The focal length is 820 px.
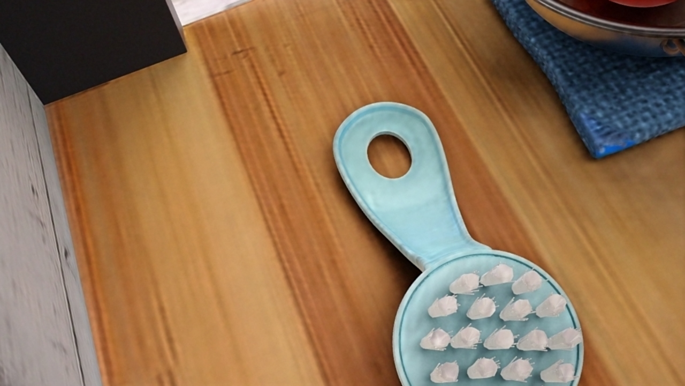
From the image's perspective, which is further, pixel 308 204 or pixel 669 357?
pixel 308 204

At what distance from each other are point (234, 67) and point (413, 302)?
0.354 feet

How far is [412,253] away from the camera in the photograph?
0.19 meters

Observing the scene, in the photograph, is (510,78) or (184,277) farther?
(510,78)

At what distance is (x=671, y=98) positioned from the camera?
21.4 centimetres

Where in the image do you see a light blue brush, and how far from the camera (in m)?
[488,310], 0.164 m

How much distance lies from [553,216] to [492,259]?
3.4cm

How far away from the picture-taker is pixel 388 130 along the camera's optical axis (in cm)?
22.3

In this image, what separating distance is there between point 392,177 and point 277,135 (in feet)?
0.12

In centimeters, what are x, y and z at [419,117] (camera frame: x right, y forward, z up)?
(2.1, 22.4, 2.1)

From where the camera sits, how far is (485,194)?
213mm

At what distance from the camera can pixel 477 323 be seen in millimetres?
177

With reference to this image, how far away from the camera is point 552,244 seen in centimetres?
20.3

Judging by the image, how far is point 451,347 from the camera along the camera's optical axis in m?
0.17

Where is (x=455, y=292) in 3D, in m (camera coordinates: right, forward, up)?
(0.024, 0.176, -0.021)

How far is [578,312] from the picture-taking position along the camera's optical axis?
192 millimetres

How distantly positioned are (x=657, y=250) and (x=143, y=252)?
131 millimetres

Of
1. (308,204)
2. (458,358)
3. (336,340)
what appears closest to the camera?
(458,358)
